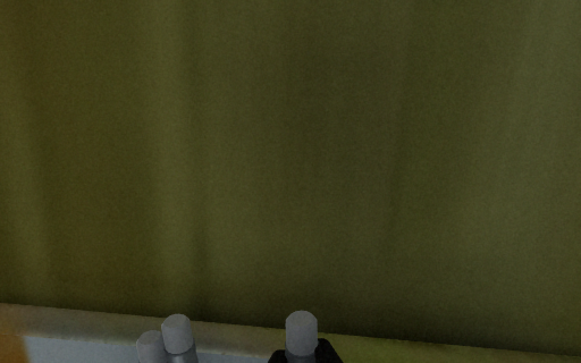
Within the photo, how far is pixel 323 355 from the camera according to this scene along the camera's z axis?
95 millimetres

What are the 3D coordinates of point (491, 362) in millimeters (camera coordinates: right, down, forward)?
(53, 48, 125)

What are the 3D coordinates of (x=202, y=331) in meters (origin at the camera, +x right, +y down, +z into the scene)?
(-0.024, 0.040, 0.127)

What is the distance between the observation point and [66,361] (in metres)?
0.123

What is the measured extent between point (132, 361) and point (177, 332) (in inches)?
0.88

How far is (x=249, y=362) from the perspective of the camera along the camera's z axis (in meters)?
0.120

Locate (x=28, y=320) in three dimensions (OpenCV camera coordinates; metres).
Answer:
(-0.070, 0.037, 0.126)

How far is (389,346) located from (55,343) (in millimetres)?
87

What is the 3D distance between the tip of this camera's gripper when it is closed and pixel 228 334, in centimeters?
2.6

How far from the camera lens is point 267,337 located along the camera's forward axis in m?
0.127

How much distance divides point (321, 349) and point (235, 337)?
3.6cm

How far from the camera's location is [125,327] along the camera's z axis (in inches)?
4.98

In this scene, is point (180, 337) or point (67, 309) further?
point (67, 309)

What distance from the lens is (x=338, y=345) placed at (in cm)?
12.6

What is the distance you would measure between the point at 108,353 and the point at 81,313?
0.016m

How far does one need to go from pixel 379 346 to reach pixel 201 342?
0.047 metres

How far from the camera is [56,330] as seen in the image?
12.3 cm

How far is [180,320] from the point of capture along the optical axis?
11.2 centimetres

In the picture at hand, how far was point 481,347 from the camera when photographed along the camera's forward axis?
13.0 centimetres

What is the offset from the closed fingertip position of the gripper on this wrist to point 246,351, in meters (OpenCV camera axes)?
(-0.014, 0.001, 0.011)

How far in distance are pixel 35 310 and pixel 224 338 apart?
2.09 inches

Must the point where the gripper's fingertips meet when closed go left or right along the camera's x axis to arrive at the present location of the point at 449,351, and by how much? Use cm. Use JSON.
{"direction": "right", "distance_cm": 4.1}
